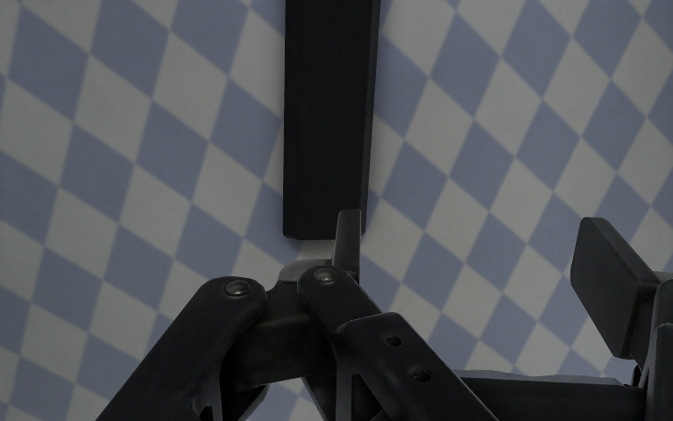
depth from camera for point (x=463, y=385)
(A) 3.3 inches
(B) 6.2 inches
(A)

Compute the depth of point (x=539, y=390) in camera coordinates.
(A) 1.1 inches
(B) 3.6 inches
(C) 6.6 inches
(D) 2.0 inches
(B)

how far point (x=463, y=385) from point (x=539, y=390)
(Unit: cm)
1.7 centimeters

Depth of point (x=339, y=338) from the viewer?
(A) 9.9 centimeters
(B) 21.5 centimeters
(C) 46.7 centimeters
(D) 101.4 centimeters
(A)

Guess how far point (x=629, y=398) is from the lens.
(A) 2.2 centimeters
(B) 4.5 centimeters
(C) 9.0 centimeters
(C)

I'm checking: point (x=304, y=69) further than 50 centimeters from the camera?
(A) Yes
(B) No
(B)

